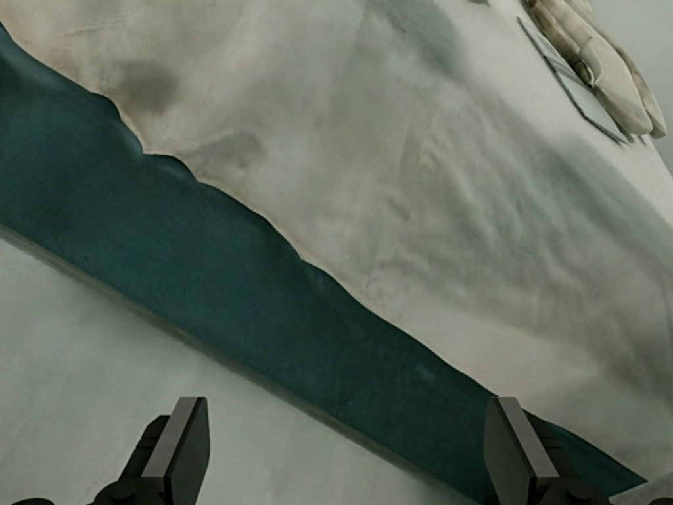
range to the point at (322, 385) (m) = 0.694
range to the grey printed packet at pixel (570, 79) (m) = 0.739
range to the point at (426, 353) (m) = 0.637
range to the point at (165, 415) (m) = 0.161
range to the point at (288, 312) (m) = 0.625
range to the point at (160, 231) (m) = 0.577
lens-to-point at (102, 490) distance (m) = 0.125
